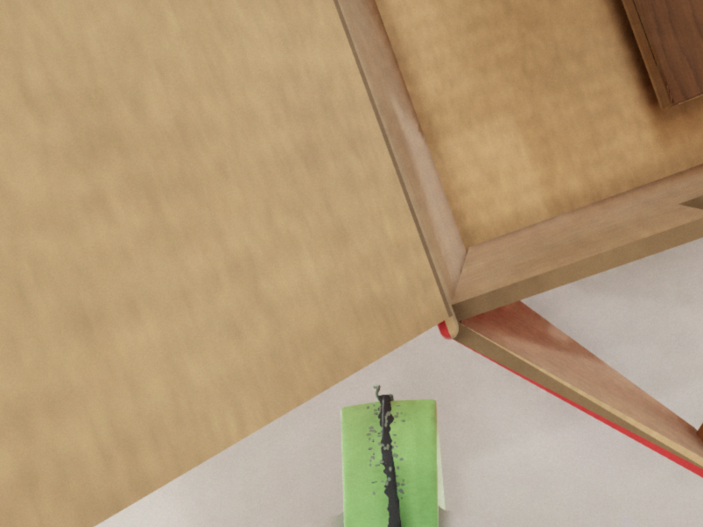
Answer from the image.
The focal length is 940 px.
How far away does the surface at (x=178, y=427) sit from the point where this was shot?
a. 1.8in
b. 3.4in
b

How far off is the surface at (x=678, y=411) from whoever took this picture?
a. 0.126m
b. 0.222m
b

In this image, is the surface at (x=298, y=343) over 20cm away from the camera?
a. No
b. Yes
a

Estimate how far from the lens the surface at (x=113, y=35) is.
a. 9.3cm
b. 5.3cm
a

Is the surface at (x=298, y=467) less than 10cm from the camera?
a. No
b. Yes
a

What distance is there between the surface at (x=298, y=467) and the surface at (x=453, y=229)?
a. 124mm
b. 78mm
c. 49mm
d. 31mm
b

